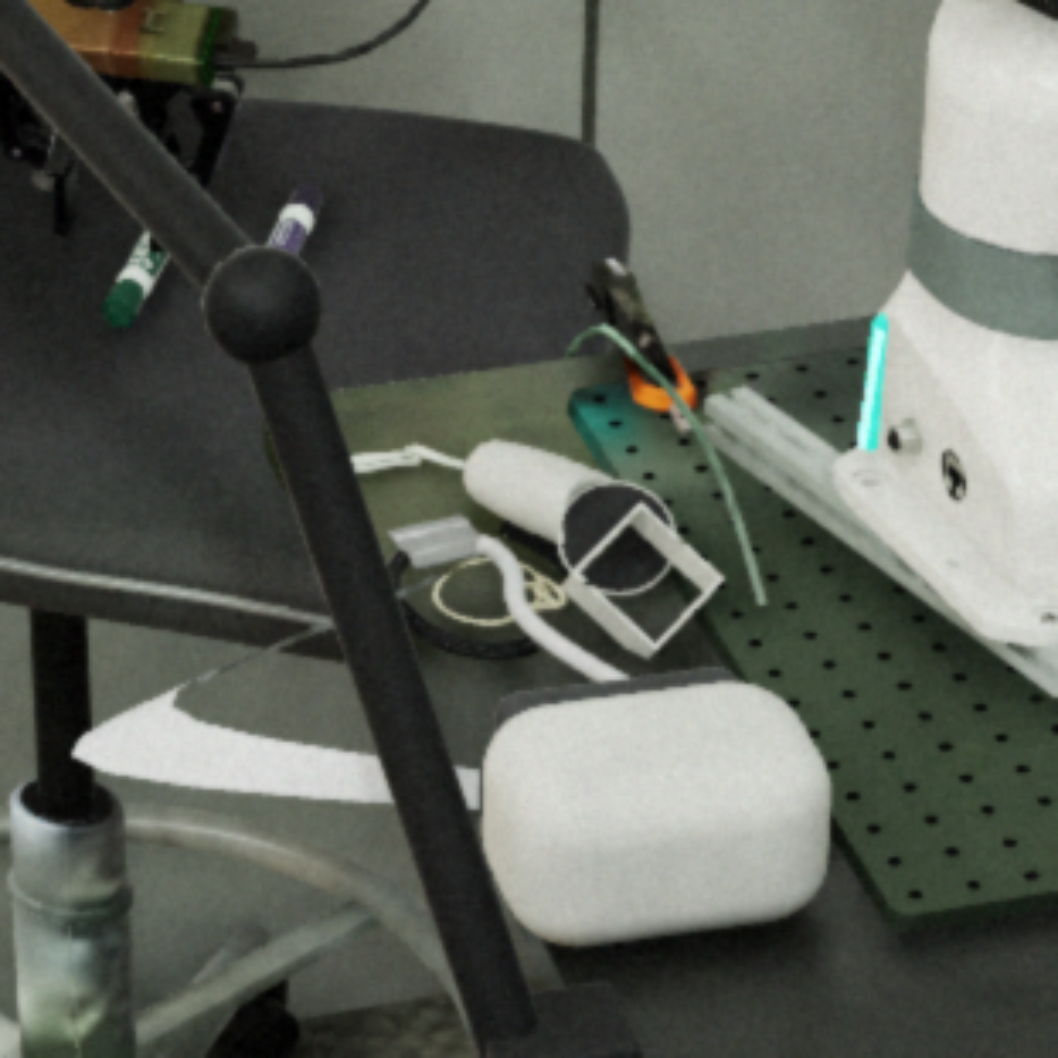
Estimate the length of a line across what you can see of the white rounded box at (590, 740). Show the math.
True size ≈ 12.3 cm
Edges: (483, 777), (754, 685)
Size in the image = sqrt((754 - 483)^2 + (777 - 685)^2) = 286 px
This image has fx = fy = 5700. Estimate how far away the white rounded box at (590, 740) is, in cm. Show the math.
Distance = focal length * true size / size in the image = 5700 * 12.3 / 286 = 245.1 cm
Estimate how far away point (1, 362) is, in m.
2.973
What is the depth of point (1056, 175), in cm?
249.3
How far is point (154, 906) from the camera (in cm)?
363.5
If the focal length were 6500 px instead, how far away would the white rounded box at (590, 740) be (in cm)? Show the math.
Distance = focal length * true size / size in the image = 6500 * 12.3 / 286 = 279.5 cm
